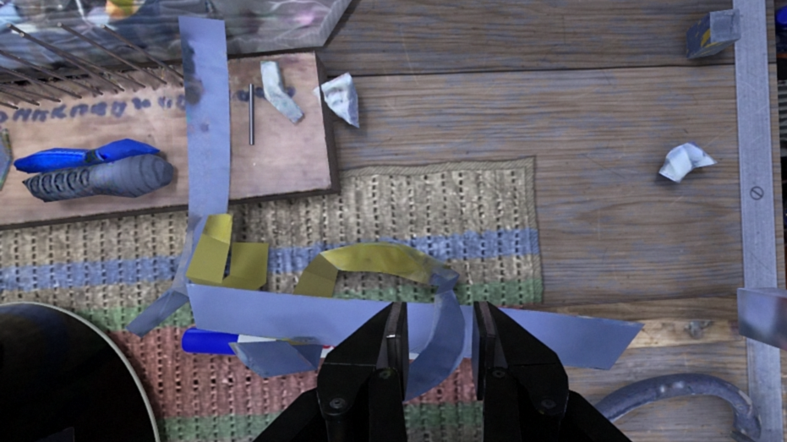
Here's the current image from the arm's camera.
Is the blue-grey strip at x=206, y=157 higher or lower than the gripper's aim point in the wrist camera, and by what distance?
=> up 5.5 cm
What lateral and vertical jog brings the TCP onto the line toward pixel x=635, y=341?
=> right 10.6 cm, down 4.2 cm
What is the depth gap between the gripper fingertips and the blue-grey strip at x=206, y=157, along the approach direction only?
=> 7.0 cm
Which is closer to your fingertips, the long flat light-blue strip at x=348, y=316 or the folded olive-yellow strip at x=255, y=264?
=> the long flat light-blue strip
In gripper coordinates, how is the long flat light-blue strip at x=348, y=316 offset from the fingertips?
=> left 4.3 cm, down 1.6 cm, forward 4.1 cm
